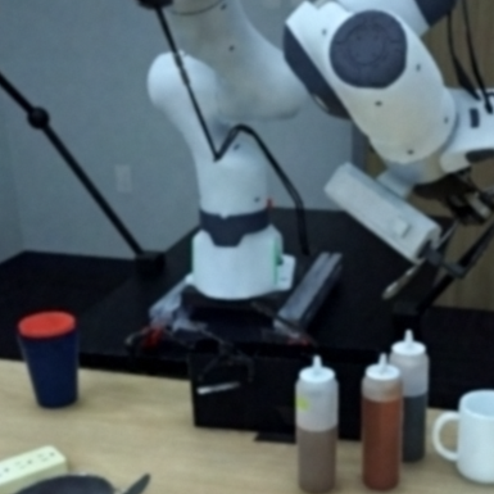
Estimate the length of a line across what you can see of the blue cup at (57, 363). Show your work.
Physical span ≈ 6.9 cm
Edges: (27, 367), (77, 361)
Apparent span = √((77 - 27)² + (367 - 361)²) = 50 px
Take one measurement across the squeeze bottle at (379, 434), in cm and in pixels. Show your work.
Physical span ≈ 4.7 cm
Edges: (361, 434), (401, 434)
Apparent span = 401 - 361 = 40 px
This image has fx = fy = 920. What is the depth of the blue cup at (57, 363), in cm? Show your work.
Distance = focal length · physical span / apparent span = 920 · 6.9 / 50 = 127.0 cm
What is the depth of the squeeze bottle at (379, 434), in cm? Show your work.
Distance = focal length · physical span / apparent span = 920 · 4.7 / 40 = 108.1 cm
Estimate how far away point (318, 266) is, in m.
1.740
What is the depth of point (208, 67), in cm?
140.8
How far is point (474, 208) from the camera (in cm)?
98.1
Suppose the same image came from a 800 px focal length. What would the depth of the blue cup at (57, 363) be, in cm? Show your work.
Distance = focal length · physical span / apparent span = 800 · 6.9 / 50 = 110.4 cm
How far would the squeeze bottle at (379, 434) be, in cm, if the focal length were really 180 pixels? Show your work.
Distance = focal length · physical span / apparent span = 180 · 4.7 / 40 = 21.1 cm
